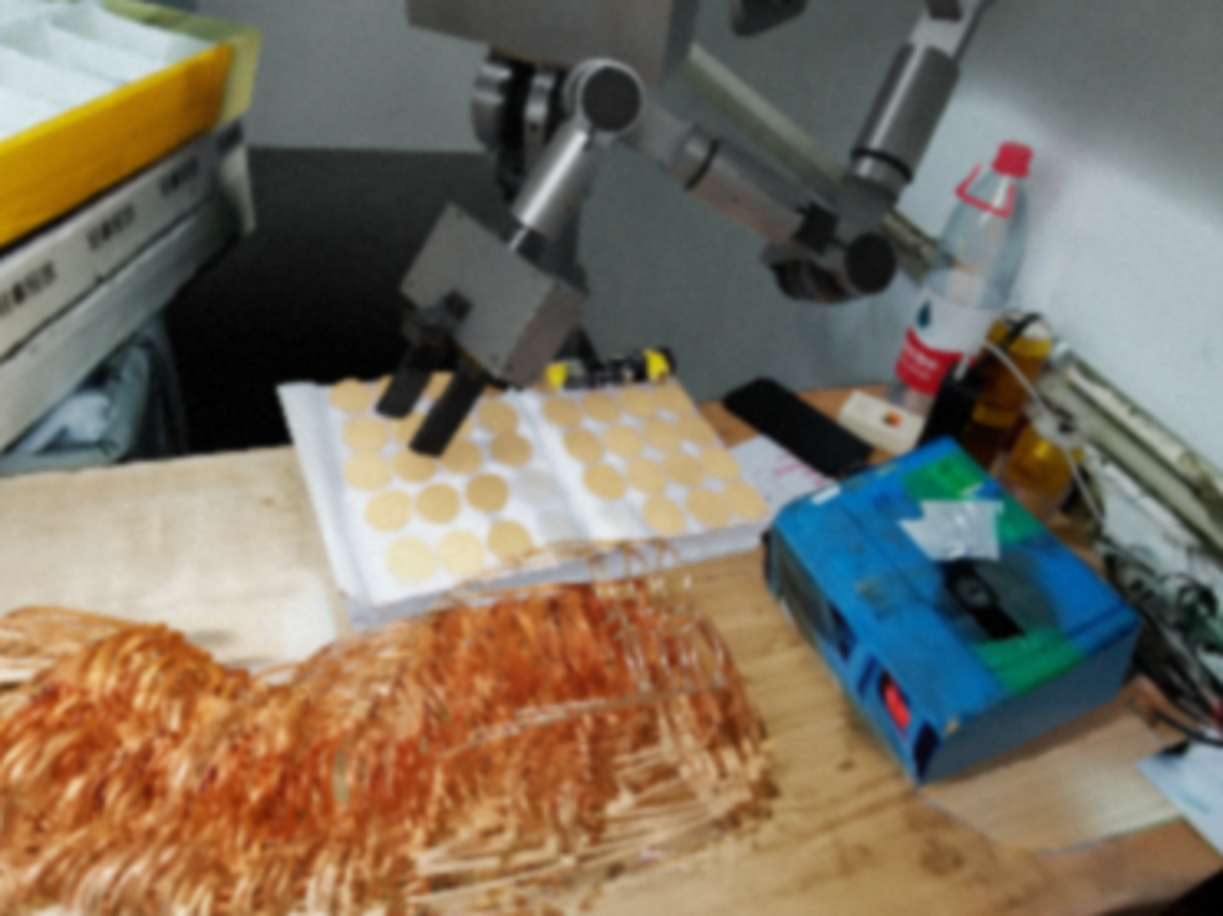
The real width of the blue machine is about 21.6 centimeters.
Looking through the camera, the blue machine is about 69.5 centimeters away.
